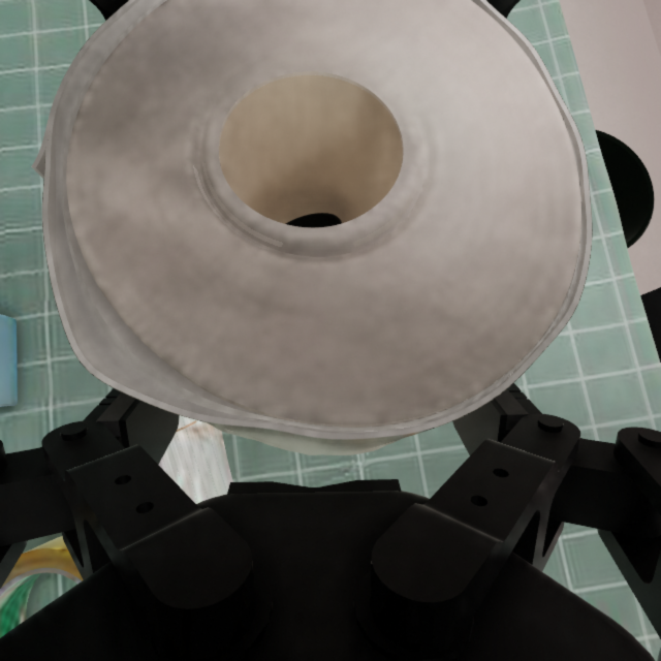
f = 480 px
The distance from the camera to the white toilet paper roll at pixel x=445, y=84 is 4 inches.
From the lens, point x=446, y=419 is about 4 inches away.
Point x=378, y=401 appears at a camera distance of 4 inches.
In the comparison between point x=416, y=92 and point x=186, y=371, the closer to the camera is point x=186, y=371.
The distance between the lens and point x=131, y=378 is 4 inches.
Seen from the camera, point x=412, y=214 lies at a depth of 4 inches.
